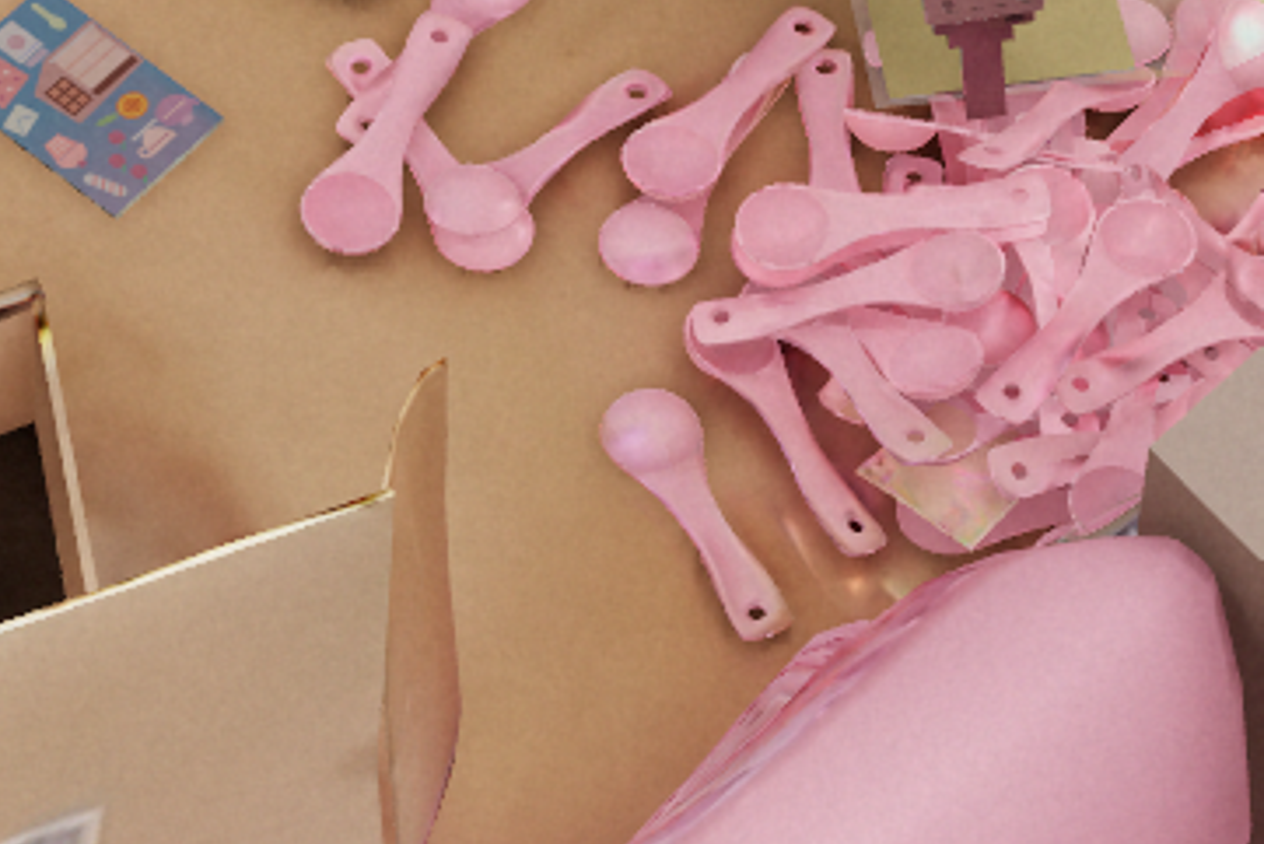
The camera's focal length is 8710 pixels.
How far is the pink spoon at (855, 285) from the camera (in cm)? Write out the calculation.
Real size ≈ 11.4 cm
Edge pixels: (694, 308), (1004, 264)
Size in pixels = sqrt((1004 - 694)^2 + (308 - 264)^2) = 313 px
Distance = focal length * real size / size in pixels = 8710 * 11.4 / 313 = 317.2 cm
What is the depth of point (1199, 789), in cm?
284.4
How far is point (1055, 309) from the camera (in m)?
3.17
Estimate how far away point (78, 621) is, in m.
2.70
